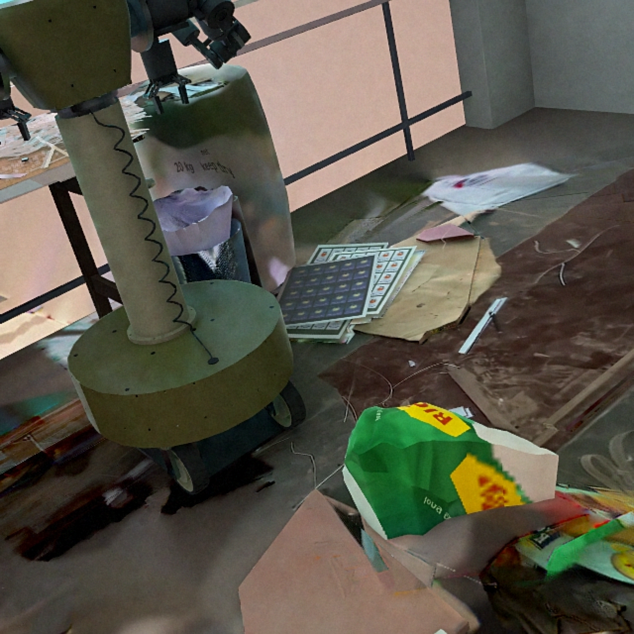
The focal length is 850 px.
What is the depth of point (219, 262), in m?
2.643
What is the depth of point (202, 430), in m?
2.048
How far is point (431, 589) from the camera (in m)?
1.711
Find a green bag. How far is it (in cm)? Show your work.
Location: (417, 464)
Endpoints: (343, 477), (554, 452)
Size in pixels = sqrt((554 - 343)**2 + (477 - 452)**2) = 212 px
True size ~ 46.2 cm
Depth = focal length * true size / size in pixels = 850 * 46.2 / 212 = 185.2 cm
